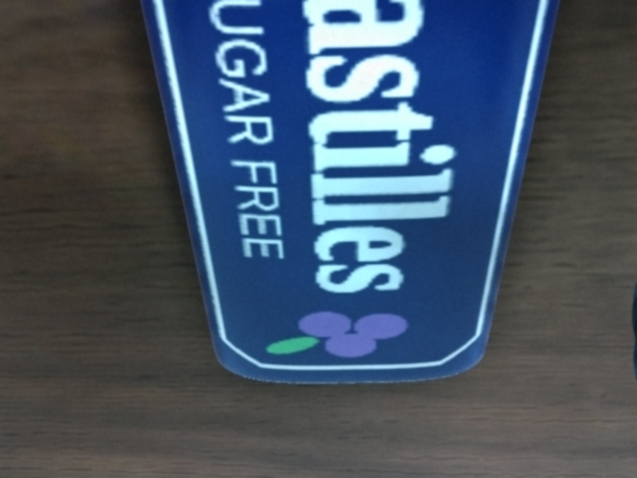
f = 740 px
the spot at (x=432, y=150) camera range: 7.7 centimetres
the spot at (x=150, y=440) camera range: 15.9 centimetres
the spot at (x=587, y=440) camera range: 15.9 centimetres
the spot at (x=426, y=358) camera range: 10.3 centimetres
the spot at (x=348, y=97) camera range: 7.2 centimetres
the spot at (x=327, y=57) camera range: 6.9 centimetres
